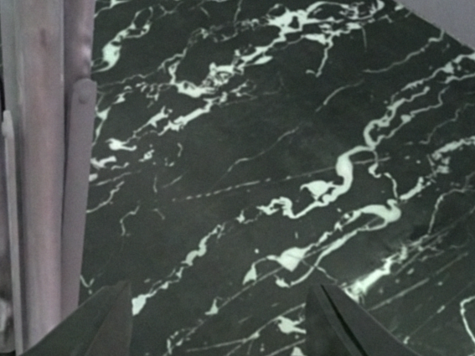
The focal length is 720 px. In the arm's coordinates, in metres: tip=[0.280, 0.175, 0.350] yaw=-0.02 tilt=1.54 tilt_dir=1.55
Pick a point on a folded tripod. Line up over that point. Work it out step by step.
Folded tripod: pixel (47, 110)
Spot straight below the gripper: below the picture
Error right in the picture ≈ -0.055 m
Error up in the picture ≈ 0.079 m
Picture right, in the arm's axes = (cos(yaw), sin(yaw)) = (cos(-0.02), sin(-0.02)) = (1.000, -0.020)
Picture up, in the arm's axes = (-sin(yaw), cos(yaw)) = (0.020, 1.000)
Move = error right × picture right + error up × picture up = -0.055 × (1.000, -0.020) + 0.079 × (0.020, 1.000) = (-0.053, 0.080) m
New position = tip + move = (0.280, 0.175) + (-0.053, 0.080) = (0.227, 0.255) m
Distance to move = √((-0.053)² + 0.080²) = 0.096 m
Lined up already (within 0.02 m)? 0.096 ≥ 0.02, so no
